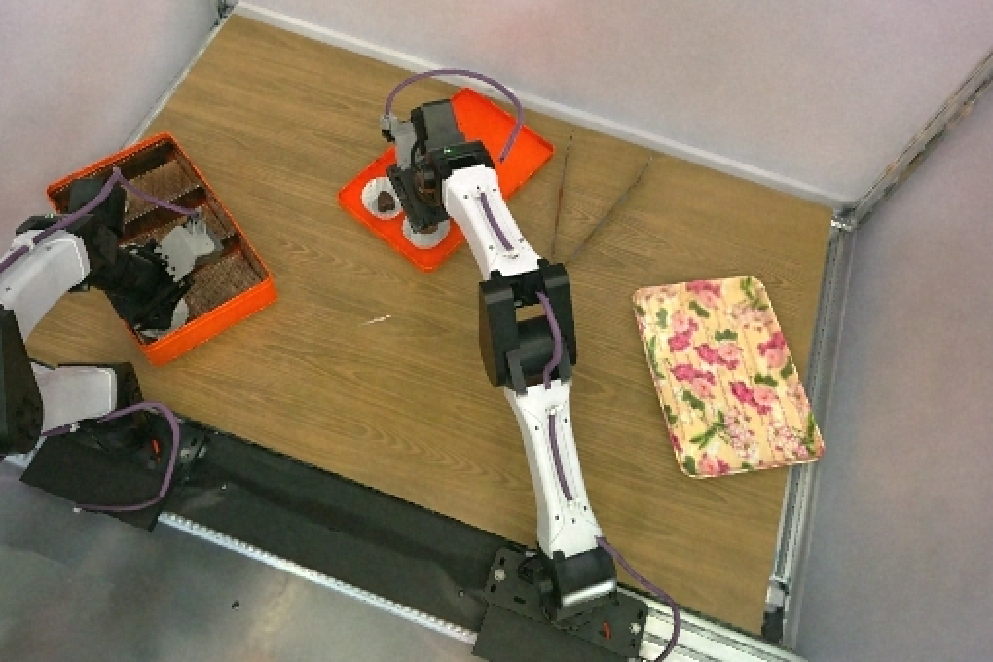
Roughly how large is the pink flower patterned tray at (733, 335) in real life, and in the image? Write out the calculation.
True span ~ 29.8 cm
Opposite edges: (700, 280), (755, 470)
Span in the image = sqrt((755 - 700)**2 + (470 - 280)**2) = 198 px
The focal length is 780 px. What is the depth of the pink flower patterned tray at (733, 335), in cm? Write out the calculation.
Depth = focal length * true span / span in the image = 780 * 29.8 / 198 = 117.4 cm
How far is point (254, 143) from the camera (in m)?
1.272
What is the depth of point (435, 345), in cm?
113.2
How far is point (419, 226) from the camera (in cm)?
111.2
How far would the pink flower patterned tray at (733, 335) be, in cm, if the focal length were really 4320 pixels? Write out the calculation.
Depth = focal length * true span / span in the image = 4320 * 29.8 / 198 = 650.2 cm
